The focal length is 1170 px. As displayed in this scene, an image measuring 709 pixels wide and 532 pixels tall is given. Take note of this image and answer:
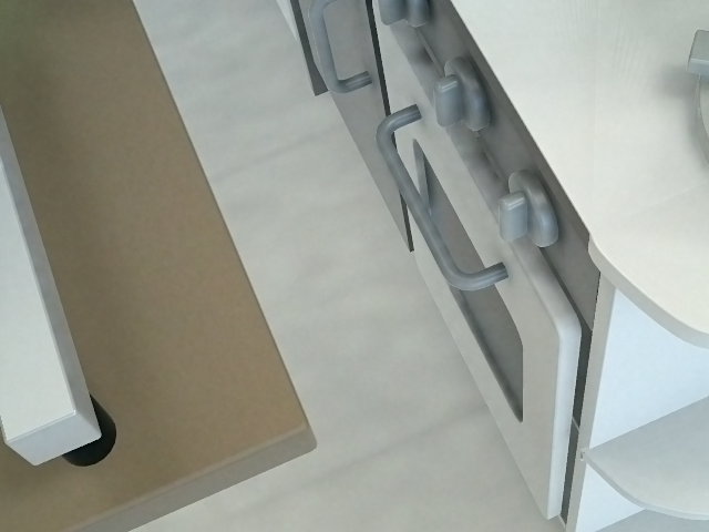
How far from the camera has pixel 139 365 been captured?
13.96 inches

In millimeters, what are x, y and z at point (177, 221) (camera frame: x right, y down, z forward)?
(-57, -14, 376)

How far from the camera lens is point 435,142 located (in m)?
0.656

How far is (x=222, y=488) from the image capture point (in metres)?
0.351

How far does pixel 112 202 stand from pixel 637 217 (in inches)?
8.22

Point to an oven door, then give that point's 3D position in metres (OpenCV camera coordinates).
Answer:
(515,287), at (0.083, 0.011, 0.608)

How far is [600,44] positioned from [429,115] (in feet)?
0.498

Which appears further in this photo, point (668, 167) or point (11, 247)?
point (668, 167)

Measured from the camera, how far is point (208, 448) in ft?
1.114

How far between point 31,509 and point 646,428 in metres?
0.418

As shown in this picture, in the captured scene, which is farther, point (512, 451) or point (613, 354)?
point (512, 451)

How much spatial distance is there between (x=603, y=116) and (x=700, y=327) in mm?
101

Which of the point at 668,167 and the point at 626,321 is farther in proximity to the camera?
the point at 626,321

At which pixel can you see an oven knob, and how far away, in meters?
(528, 192), 0.520 meters

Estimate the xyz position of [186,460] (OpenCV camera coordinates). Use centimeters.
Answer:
(-4.8, 5.6, 33.9)

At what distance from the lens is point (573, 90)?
0.497 metres

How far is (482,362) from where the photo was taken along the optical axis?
0.830 m

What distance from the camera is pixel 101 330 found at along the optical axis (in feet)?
1.186

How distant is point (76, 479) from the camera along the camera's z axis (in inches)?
13.40
